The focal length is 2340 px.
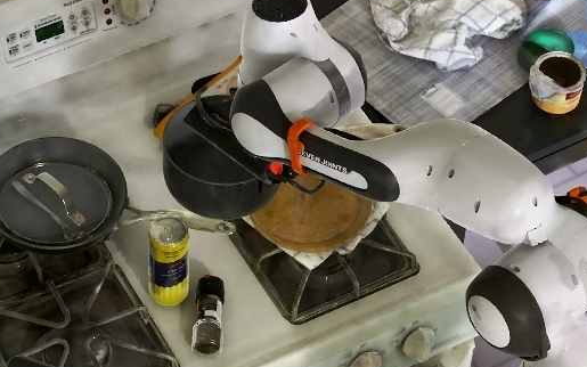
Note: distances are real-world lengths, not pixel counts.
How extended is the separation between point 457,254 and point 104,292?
1.678 ft

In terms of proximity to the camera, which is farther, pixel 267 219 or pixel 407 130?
pixel 267 219

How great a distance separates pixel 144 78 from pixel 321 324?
0.514 meters

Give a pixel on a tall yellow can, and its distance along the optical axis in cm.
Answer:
(166, 280), 325.5 cm

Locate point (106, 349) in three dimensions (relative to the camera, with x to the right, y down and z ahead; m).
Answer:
(-0.260, 0.231, 3.251)

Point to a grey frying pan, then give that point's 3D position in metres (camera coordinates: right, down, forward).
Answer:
(30, 156), at (-0.382, -0.039, 3.390)

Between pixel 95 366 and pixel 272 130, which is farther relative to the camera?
pixel 95 366

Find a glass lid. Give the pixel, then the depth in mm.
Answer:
(45, 210), 3316 mm

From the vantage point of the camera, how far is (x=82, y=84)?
11.484ft

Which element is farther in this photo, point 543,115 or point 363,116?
point 543,115

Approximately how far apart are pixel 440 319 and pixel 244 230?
12.40 inches

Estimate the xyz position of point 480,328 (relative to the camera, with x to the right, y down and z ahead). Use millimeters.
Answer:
(211, 164, 2643)

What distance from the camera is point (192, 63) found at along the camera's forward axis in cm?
358.2

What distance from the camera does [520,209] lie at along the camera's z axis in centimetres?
262.3

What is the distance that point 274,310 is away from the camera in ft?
10.869

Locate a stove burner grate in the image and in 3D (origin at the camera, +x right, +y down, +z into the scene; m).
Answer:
(404, 251), at (0.158, 0.097, 3.346)

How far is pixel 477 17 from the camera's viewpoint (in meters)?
3.856

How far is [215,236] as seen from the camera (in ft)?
11.131

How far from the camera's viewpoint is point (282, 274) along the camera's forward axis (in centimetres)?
337.8

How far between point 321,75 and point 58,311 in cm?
69.7

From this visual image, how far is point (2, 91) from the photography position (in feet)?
11.020
